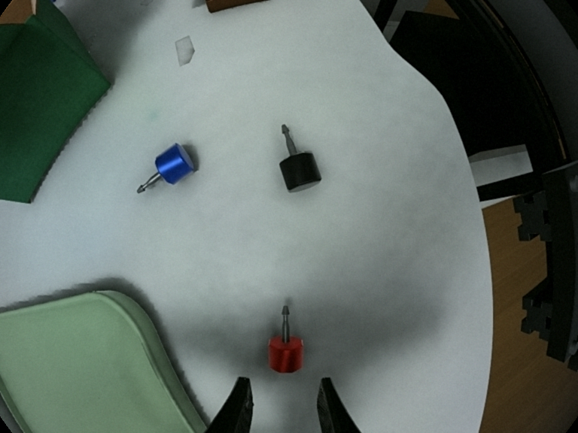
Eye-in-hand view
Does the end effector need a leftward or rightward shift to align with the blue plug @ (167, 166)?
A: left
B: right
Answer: A
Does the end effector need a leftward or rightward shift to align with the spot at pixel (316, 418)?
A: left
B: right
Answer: B
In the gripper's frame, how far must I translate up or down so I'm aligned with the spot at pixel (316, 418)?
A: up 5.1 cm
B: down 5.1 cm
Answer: B
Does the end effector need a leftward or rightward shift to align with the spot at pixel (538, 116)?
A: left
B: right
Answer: B
